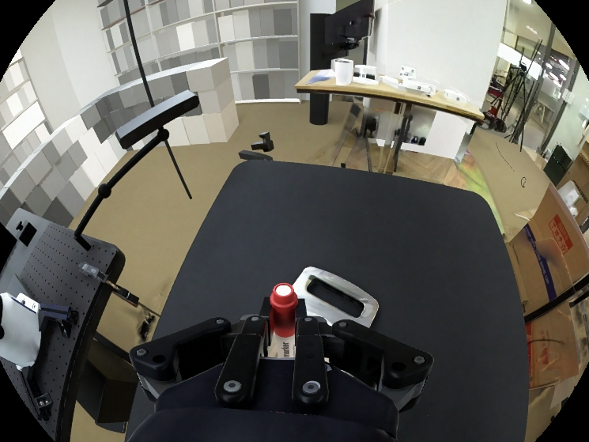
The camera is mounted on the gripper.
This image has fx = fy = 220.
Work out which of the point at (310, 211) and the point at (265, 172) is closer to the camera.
The point at (310, 211)
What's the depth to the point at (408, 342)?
11 inches
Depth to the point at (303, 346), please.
3 inches
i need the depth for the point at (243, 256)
15 inches
